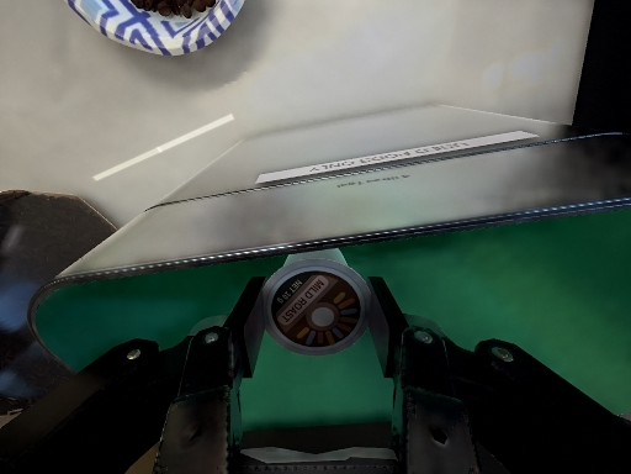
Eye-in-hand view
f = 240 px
From the lens, the paper bowl at (158, 33) is about 18.1 cm away.
Seen from the camera, of the spot at pixel (588, 47) and the white coffee pod at (303, 314) the further one is the spot at pixel (588, 47).
Depth-wise, the spot at pixel (20, 104) exceeds the spot at pixel (449, 354) by 16.1 cm.
The estimated distance from the paper bowl at (158, 33) to the white coffee pod at (303, 314) is 22.8 cm.
